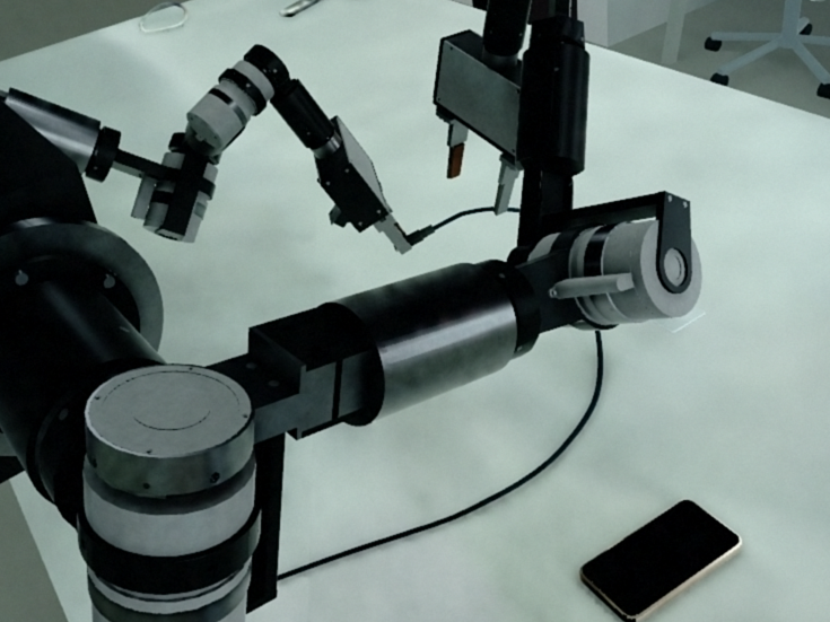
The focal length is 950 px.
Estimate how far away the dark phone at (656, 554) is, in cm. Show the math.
True span ≈ 7.5 cm
Opposite edges: (638, 528), (683, 591)
Span in pixels = √((683 - 638)² + (591 - 528)²) = 77 px
Depth = focal length · true span / span in pixels = 950 · 7.5 / 77 = 92.5 cm
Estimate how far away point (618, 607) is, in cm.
88.2
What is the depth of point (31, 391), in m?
0.63
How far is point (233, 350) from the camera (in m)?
1.33
